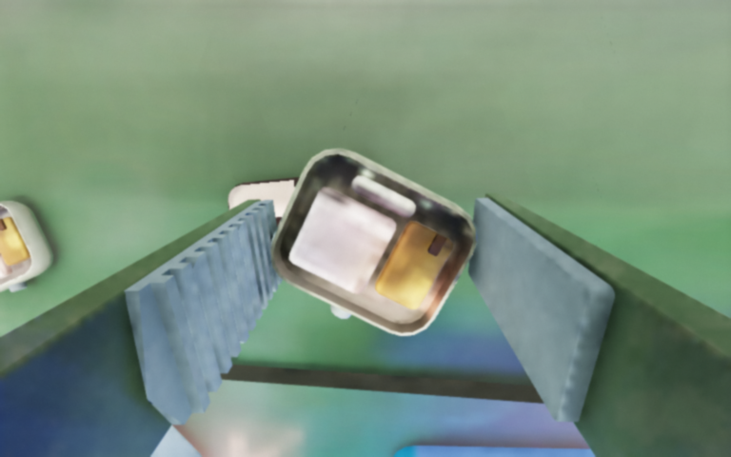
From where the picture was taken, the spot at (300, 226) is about 8.2 centimetres away.
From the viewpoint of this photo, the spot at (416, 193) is 7.9 centimetres away.
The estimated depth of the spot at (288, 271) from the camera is 8.3 centimetres.
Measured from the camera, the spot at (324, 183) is 7.9 centimetres away.
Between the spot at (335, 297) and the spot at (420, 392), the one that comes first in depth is the spot at (335, 297).
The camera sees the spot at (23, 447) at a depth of 2.7 centimetres.
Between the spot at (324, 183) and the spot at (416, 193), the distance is 2.5 centimetres.
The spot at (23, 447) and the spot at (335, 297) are 6.1 centimetres apart.
